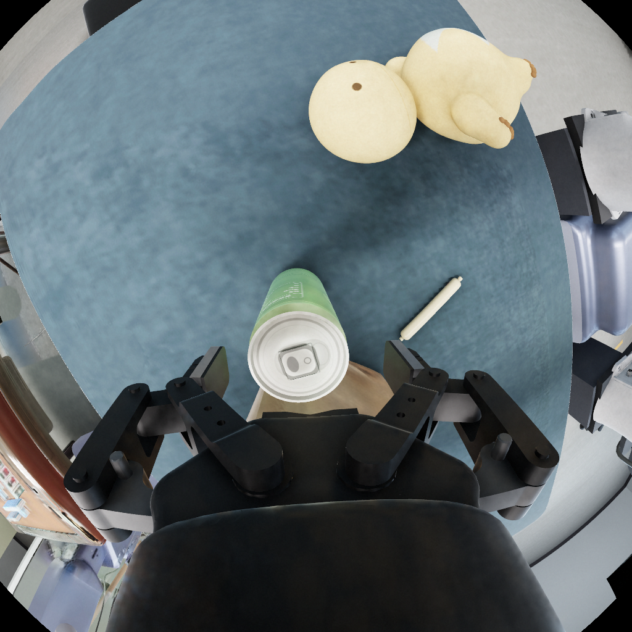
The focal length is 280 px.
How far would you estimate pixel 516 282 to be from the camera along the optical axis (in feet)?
0.970

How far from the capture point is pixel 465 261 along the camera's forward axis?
28.4 centimetres

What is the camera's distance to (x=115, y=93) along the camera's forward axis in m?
0.197

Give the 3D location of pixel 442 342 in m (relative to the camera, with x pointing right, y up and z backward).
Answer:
(0.149, -0.032, -0.311)

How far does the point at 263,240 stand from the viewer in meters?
0.265

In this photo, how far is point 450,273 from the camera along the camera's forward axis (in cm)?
28.7

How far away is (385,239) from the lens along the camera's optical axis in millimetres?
272

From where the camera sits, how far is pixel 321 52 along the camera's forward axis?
8.15 inches

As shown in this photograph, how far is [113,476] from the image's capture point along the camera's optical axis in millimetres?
57

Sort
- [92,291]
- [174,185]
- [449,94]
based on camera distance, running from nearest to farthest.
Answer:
1. [449,94]
2. [174,185]
3. [92,291]

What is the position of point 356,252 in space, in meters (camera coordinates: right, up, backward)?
(0.040, 0.063, -0.274)

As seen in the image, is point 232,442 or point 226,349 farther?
point 226,349

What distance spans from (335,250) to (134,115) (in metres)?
0.274

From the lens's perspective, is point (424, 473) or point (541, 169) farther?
point (541, 169)

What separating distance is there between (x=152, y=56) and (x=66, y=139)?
0.145 m

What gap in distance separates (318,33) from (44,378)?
1.925 metres
